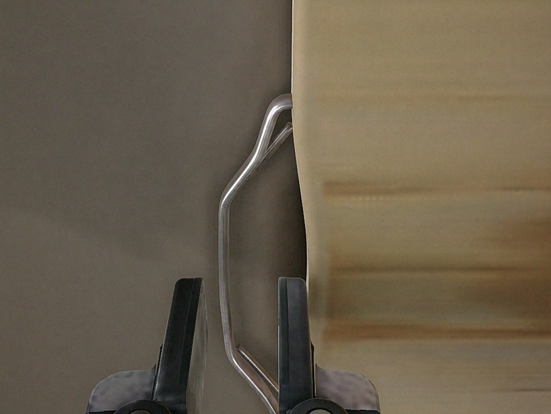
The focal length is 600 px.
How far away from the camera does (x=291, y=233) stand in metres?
0.162

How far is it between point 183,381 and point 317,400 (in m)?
0.026

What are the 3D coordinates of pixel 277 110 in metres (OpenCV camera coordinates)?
(0.001, -0.021, 0.130)

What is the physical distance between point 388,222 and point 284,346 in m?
0.041

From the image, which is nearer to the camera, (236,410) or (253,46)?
(253,46)

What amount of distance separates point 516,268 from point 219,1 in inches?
3.78

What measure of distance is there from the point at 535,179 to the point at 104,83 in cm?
10.1

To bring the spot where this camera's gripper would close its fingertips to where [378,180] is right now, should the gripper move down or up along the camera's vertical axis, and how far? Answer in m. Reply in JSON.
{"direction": "up", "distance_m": 0.031}

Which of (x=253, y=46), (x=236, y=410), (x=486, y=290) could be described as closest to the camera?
(x=253, y=46)

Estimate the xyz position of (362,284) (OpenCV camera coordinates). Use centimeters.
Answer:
(2.2, 2.0, 15.3)

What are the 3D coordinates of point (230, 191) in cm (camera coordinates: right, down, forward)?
(-1.1, -0.4, 14.3)

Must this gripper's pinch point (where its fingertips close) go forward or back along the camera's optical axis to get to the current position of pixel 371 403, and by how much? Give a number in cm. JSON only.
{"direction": "back", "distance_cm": 3.4}

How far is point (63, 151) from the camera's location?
0.487 feet

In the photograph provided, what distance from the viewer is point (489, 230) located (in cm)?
14.4

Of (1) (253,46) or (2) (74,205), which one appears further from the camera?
(2) (74,205)

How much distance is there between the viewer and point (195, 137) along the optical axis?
0.146 m

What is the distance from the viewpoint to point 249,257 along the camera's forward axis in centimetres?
16.6

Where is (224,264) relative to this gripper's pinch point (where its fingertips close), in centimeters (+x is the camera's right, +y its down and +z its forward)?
(-0.5, -1.0, 0.7)

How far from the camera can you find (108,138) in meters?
0.147

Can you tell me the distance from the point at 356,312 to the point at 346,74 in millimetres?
66

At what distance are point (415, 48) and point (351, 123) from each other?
2.0 cm

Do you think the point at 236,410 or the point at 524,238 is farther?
the point at 236,410

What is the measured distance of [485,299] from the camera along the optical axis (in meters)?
0.156

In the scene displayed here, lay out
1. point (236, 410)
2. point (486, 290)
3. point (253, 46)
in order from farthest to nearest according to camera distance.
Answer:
point (236, 410), point (486, 290), point (253, 46)

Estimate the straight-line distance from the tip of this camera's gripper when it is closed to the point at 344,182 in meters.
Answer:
0.040

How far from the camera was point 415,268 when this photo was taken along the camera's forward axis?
150 millimetres

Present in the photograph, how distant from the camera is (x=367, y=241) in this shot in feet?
0.479
